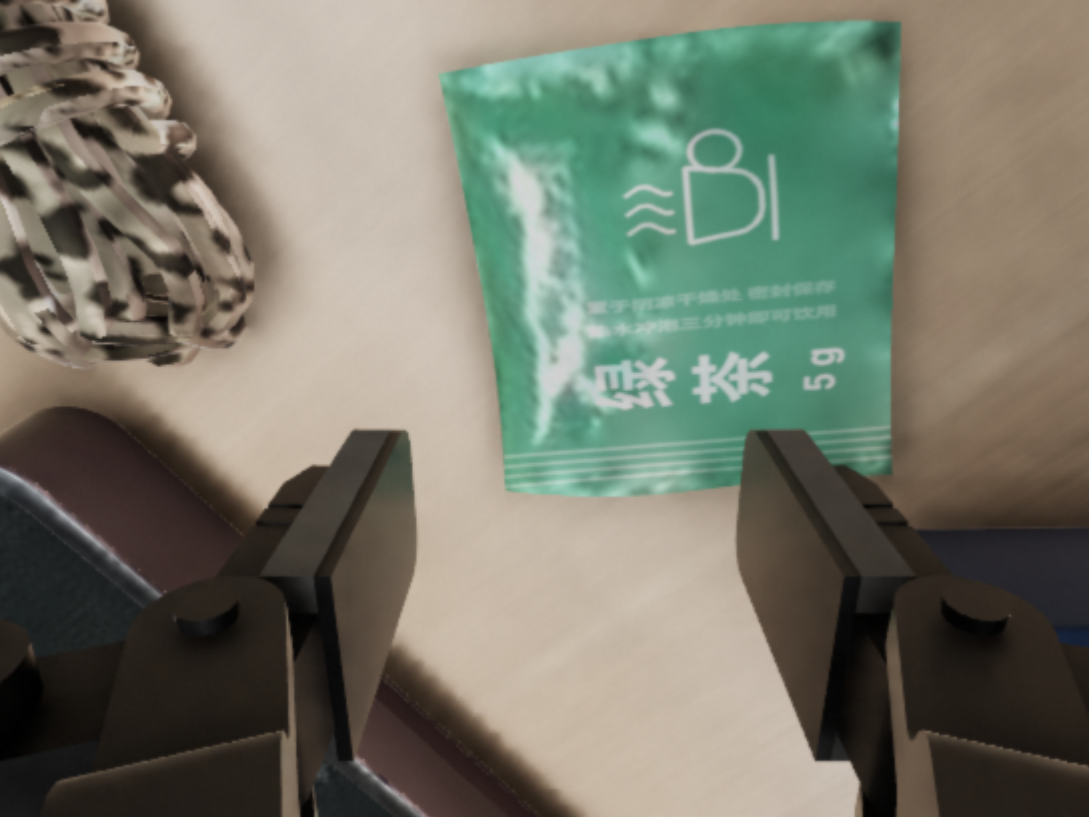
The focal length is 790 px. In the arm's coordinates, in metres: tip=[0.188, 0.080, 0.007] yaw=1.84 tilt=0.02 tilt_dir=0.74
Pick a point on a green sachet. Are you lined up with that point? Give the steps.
Green sachet: at (745, 255)
Where the gripper would land: (567, 346)
Error right in the image ≈ 0.037 m
Error up in the image ≈ 0.020 m
Image right, in the arm's axes = (cos(yaw), sin(yaw)) = (cos(1.84), sin(1.84)) = (-0.266, 0.964)
Image up, in the arm's axes = (-sin(yaw), cos(yaw)) = (-0.964, -0.266)
Move = error right × image right + error up × image up = 0.037 × (-0.266, 0.964) + 0.020 × (-0.964, -0.266) = (-0.029, 0.030) m
New position = tip + move = (0.188, 0.080) + (-0.029, 0.030) = (0.159, 0.110) m
Length of the move = √((-0.029)² + 0.030²) = 0.042 m
Lined up (within 0.02 m)? 0.042 ≥ 0.02, so no
